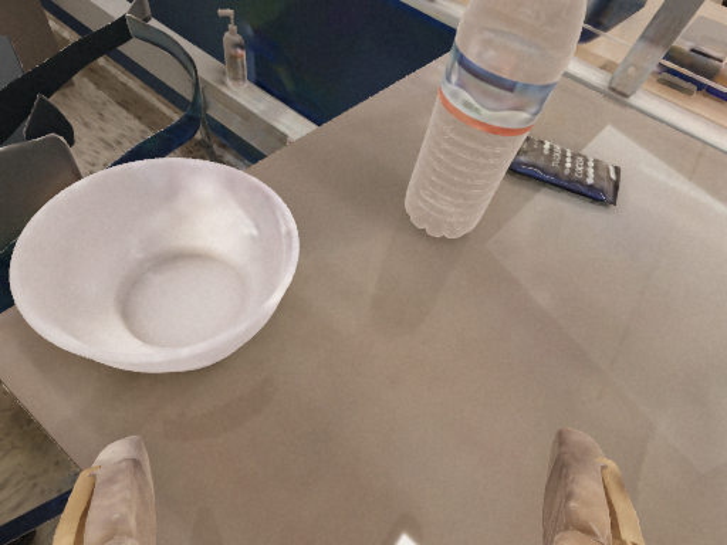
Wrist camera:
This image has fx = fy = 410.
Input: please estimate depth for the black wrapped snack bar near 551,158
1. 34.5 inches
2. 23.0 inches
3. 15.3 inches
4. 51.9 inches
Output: 3.
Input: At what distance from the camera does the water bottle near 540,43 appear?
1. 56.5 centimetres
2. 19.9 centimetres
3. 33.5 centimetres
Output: 2.
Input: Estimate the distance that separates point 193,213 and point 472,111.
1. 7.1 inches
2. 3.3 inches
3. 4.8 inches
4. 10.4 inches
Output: 1.
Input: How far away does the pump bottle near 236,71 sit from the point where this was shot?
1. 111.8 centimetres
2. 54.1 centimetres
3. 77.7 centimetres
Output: 1.
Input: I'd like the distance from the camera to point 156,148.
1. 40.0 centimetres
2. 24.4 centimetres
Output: 1.
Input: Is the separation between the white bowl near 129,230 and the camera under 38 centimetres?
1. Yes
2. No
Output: 1.
